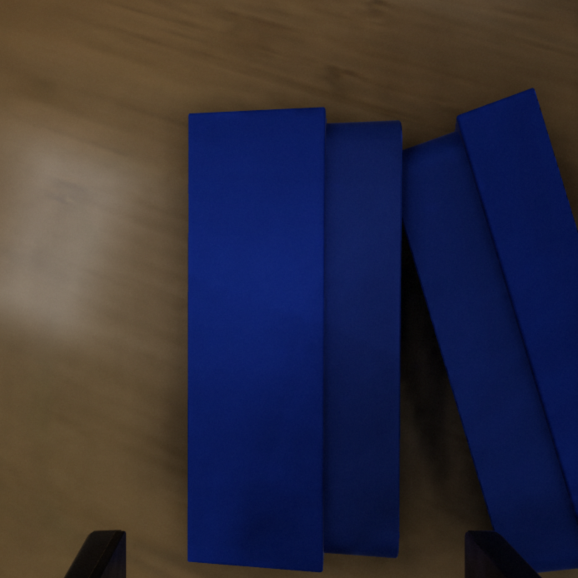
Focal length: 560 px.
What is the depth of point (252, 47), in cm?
18.5
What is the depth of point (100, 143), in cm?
19.4
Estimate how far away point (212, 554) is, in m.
0.157
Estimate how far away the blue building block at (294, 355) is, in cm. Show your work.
Physical span ≈ 12.6 cm
Opposite edges: (294, 108), (294, 570)
Span in the image = 570 − 108 = 462 px
Depth = focal length × physical span ÷ span in the image = 560 × 12.6 ÷ 462 = 15.3 cm
